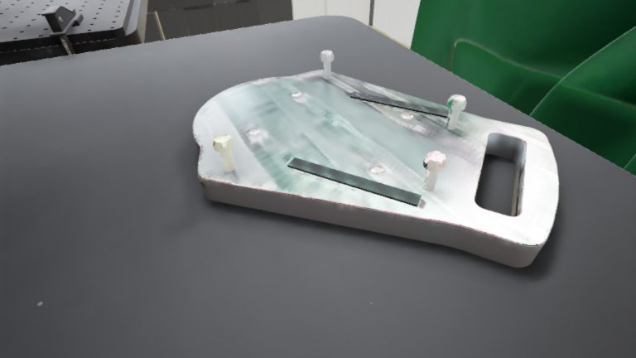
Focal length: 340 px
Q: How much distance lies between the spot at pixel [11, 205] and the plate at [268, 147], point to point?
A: About 7.4 in
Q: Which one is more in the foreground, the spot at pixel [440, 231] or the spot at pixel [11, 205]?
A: The spot at pixel [440, 231]
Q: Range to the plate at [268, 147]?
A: About 10.0 in
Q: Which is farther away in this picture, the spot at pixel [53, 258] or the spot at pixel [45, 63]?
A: The spot at pixel [45, 63]
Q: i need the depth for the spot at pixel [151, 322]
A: About 6.9 in
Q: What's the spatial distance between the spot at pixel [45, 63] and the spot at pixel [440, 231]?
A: About 20.5 in
